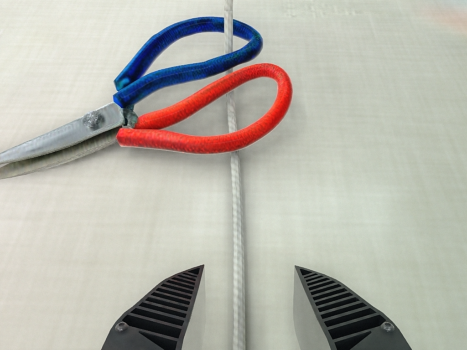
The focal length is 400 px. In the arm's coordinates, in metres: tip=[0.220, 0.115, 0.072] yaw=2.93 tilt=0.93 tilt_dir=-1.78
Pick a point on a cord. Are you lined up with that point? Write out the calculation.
Cord: pixel (238, 325)
Spot straight below the gripper: (247, 315)
Gap right in the image: about -0.004 m
Gap up in the image: about -0.006 m
Image right, in the arm's axes = (cos(yaw), sin(yaw)) = (cos(2.93), sin(2.93)) = (-0.978, 0.210)
Image up, in the arm's axes = (-sin(yaw), cos(yaw)) = (-0.210, -0.978)
Move = gap right * image right + gap up * image up = -0.004 * (-0.978, 0.210) + (-0.006) * (-0.210, -0.978) = (0.005, 0.005) m
New position = tip + move = (0.220, 0.115) + (0.005, 0.005) = (0.225, 0.120) m
Distance to move = sqrt(0.005^2 + 0.005^2) = 0.007 m
Lined up (within 0.02 m)? 0.007 < 0.02, so yes
